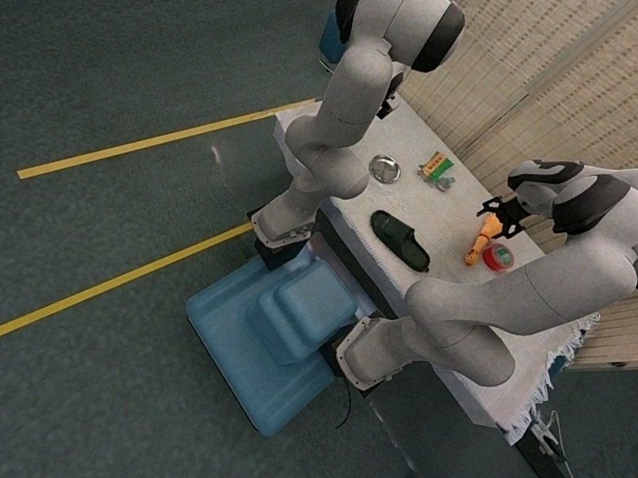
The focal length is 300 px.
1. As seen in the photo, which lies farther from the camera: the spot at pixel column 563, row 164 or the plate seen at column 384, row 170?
The plate seen at column 384, row 170
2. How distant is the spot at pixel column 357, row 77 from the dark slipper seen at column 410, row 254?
0.767 m
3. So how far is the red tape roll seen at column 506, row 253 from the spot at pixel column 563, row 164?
0.593 m
